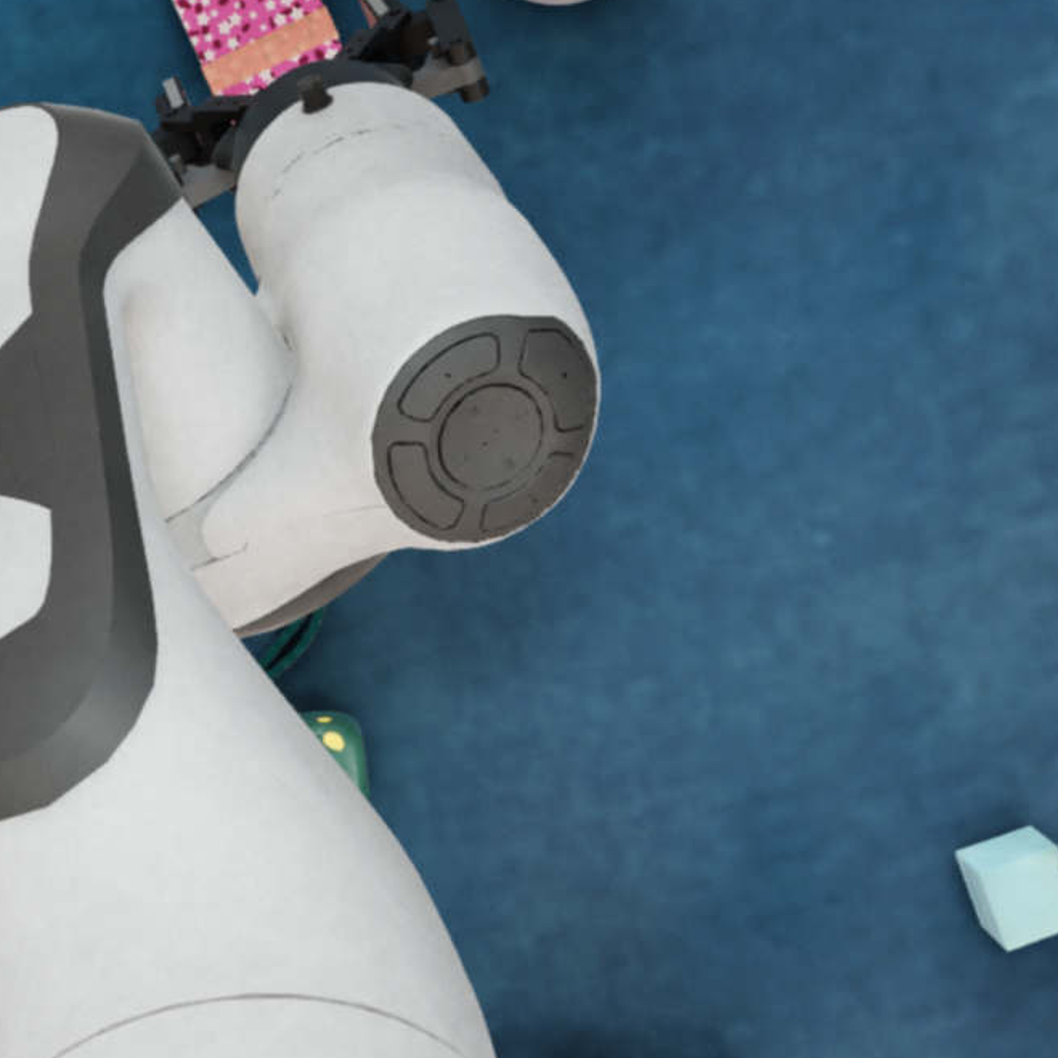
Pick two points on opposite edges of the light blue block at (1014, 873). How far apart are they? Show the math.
Physical size ≈ 4.6 cm
Opposite edges: (1001, 836), (1039, 940)
Size in pixels = √((1039 - 1001)² + (940 - 836)²) = 111 px
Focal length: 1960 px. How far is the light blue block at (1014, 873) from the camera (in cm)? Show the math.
Distance = focal length · physical size / size in pixels = 1960 · 4.6 / 111 = 81.2 cm
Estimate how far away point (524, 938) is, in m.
0.876
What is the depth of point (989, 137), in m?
0.872
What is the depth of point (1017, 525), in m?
0.873
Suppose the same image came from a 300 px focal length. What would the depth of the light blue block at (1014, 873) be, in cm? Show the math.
Distance = focal length · physical size / size in pixels = 300 · 4.6 / 111 = 12.4 cm
